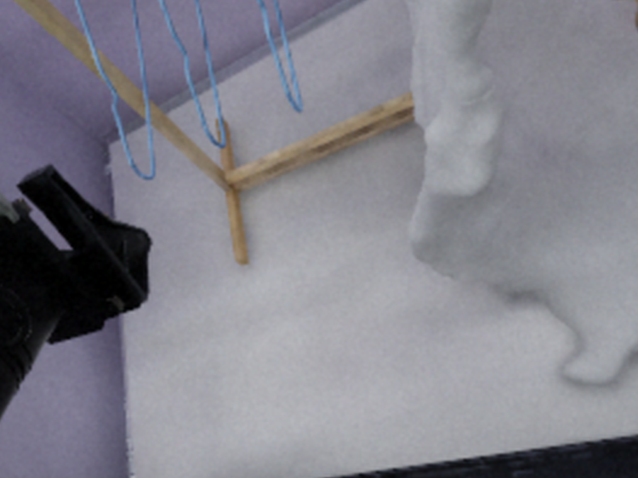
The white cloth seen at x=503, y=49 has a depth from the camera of 52.0 cm.
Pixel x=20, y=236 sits 23.0 cm from the camera.
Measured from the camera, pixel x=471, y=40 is 30.5 cm away.
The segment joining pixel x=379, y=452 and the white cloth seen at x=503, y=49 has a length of 45.9 cm.
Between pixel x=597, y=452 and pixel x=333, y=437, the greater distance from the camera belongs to pixel x=333, y=437.
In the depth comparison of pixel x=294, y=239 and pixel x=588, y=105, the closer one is pixel x=588, y=105.
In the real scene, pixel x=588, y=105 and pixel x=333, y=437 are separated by 47.2 cm, point to point.
